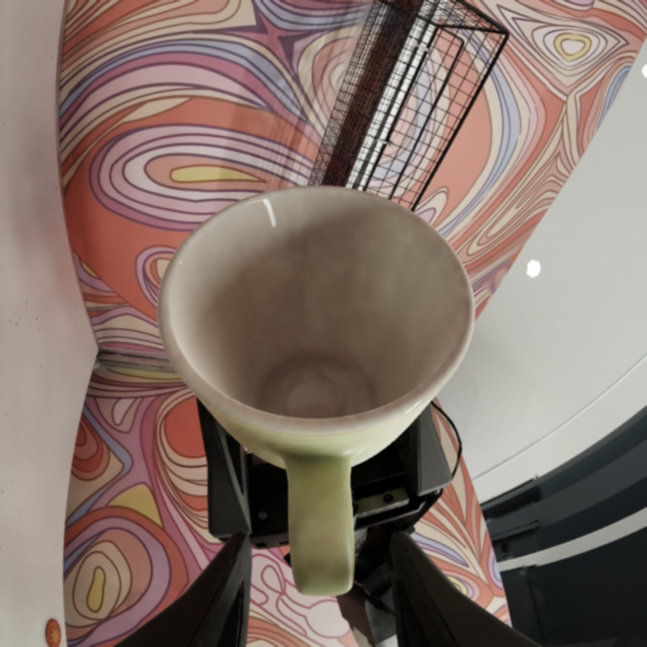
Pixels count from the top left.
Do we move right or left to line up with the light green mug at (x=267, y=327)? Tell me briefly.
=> Easy: left.
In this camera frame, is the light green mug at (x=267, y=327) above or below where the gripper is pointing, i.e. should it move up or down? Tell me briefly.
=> I'd say up.
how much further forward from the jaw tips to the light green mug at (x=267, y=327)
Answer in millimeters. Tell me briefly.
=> Approx. 82 mm.
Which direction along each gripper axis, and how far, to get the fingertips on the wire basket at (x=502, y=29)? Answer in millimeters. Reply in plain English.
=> 162 mm right, 289 mm up and 168 mm forward in the gripper frame.
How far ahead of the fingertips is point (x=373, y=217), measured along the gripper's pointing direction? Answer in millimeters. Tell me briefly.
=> Point (x=373, y=217): 50 mm.
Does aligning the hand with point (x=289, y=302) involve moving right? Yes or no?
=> No.
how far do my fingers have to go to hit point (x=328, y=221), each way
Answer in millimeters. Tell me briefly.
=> Shift 5 mm right, 93 mm up and 58 mm forward.
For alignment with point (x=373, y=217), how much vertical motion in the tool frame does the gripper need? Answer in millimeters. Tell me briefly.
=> Looks like 94 mm up.
